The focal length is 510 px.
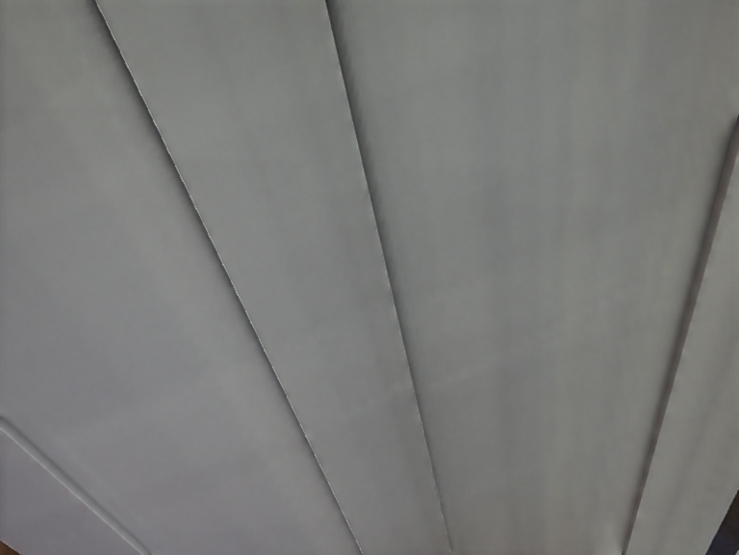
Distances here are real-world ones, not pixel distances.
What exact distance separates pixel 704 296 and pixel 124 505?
0.545m

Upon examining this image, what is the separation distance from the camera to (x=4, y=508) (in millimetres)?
467

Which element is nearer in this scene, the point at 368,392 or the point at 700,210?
the point at 700,210

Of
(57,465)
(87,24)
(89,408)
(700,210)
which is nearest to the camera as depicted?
(87,24)

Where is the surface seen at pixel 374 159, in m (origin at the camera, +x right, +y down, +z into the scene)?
(0.003, -0.068, 0.294)

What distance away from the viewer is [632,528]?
0.612 metres

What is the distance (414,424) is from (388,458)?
0.176 feet

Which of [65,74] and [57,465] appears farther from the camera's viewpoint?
[57,465]

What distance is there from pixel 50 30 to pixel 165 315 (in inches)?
7.19

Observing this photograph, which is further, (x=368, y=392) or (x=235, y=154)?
(x=368, y=392)

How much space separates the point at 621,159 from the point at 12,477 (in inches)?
21.24

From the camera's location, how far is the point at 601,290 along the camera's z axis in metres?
0.374

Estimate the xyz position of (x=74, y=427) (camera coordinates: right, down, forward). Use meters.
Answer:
(-0.243, 0.123, 0.418)

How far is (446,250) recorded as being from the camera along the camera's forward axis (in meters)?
0.339

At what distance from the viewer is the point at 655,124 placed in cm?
29.6

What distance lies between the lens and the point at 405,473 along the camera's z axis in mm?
491

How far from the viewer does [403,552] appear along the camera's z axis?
0.597m

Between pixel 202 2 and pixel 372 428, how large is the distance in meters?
0.341

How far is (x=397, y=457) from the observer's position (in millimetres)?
473

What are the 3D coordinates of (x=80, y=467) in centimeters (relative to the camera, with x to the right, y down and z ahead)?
(-25.8, 17.0, 45.2)

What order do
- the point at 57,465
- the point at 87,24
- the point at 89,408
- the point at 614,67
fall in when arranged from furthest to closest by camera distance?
the point at 57,465, the point at 89,408, the point at 614,67, the point at 87,24

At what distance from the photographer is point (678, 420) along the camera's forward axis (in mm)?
476

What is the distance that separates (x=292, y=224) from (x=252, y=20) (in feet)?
0.371
